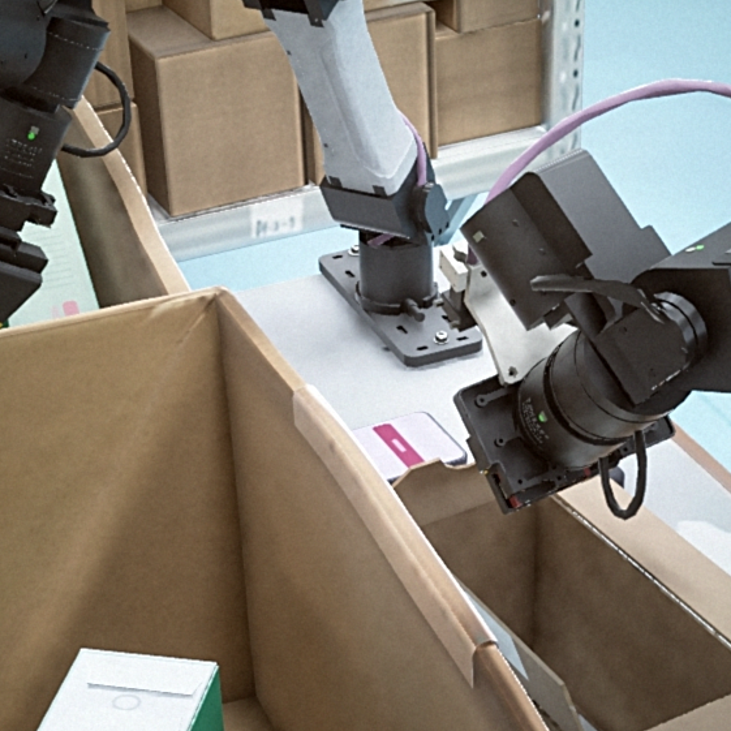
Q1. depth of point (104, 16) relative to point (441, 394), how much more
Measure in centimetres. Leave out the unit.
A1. 44

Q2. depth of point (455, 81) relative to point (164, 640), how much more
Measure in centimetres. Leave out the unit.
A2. 106

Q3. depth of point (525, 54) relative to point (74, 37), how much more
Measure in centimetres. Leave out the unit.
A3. 111

